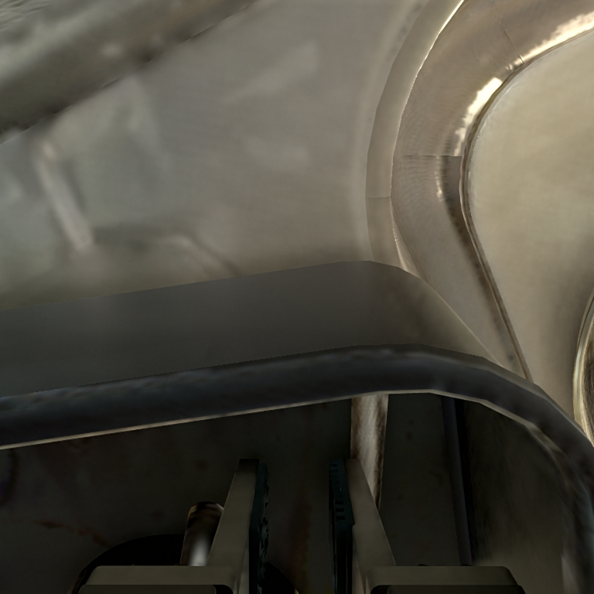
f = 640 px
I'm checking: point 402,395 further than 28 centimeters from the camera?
No.
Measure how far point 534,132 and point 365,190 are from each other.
9.8 centimeters.
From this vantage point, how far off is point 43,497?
20.1 centimeters.
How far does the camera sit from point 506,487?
15.6 centimeters.
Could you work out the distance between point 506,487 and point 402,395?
4.3 centimeters.
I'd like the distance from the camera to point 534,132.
26.3 centimeters.
